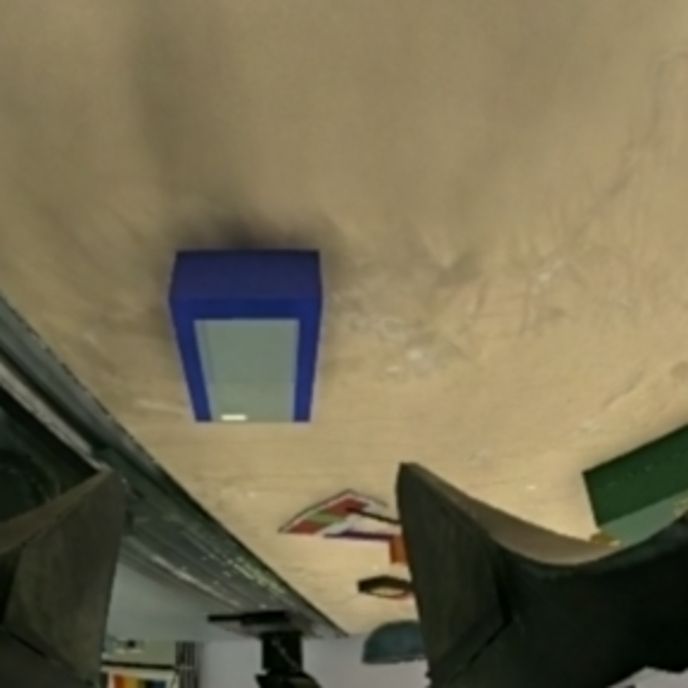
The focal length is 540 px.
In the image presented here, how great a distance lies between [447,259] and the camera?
178 mm

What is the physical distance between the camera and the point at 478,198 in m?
0.158

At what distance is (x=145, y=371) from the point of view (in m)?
0.213

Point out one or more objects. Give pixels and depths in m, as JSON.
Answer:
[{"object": "blue rectangular container", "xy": [221, 349], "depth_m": 0.171}]

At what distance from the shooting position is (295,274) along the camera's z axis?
161mm

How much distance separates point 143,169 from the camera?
139 mm

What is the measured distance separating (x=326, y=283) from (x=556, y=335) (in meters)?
0.104

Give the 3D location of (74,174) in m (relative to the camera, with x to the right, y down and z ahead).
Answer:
(-0.077, -0.050, 0.136)

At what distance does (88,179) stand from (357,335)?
0.113 meters

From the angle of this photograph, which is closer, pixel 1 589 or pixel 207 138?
pixel 1 589

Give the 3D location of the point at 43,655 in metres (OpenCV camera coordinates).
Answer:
(-0.056, 0.059, 0.078)

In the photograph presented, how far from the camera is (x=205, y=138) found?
5.27 inches

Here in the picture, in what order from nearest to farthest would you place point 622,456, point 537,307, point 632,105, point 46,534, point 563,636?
point 563,636, point 46,534, point 632,105, point 537,307, point 622,456

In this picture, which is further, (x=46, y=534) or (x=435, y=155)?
(x=435, y=155)

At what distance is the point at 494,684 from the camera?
80 mm

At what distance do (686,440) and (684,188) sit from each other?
212 millimetres

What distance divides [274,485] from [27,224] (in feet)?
0.711

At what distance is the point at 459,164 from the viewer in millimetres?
148
